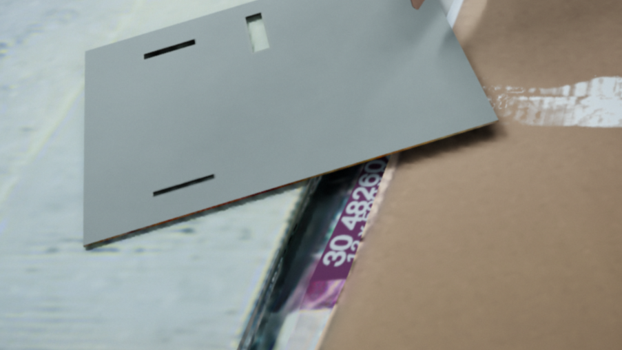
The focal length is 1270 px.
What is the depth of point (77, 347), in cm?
55.9
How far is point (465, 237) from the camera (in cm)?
56.8
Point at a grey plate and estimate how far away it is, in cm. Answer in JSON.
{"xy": [313, 82], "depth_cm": 68.9}
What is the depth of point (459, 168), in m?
0.611
